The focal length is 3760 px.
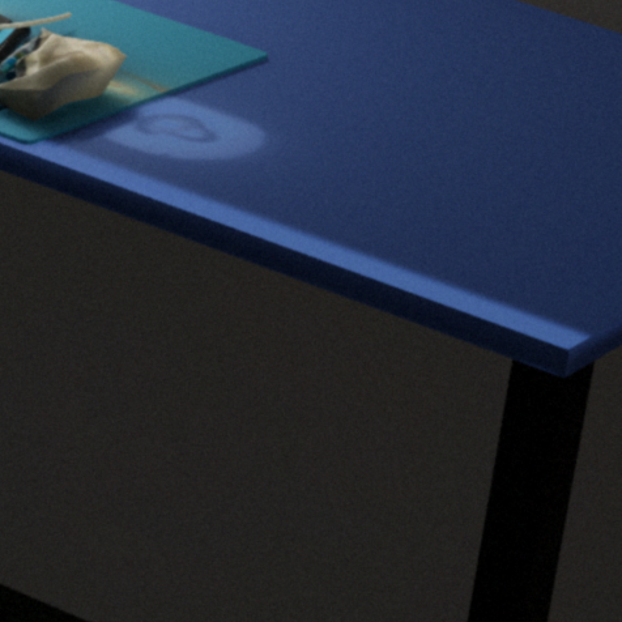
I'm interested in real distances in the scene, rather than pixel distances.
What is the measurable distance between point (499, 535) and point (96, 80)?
17.01 inches

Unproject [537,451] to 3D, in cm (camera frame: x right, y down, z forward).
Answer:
(14.9, 9.2, 247.1)

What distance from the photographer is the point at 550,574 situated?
2.530 metres

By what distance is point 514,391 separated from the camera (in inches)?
97.19

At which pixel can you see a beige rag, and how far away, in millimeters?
[55,80], 2575 millimeters

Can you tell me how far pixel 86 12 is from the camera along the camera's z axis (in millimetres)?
2809

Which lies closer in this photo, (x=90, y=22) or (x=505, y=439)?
(x=505, y=439)

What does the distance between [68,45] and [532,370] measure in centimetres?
42.5

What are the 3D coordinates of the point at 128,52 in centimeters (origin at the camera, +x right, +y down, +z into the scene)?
(-13.3, -18.8, 273.7)

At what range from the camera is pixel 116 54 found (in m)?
2.628

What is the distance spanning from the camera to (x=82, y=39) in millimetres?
2641

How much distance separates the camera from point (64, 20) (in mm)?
2785

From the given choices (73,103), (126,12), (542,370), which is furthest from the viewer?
(126,12)

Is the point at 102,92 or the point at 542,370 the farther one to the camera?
the point at 102,92

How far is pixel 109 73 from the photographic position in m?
2.633

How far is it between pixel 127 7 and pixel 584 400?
1.818 ft

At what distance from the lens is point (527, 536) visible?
2493 millimetres

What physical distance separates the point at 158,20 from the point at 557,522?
0.547 m
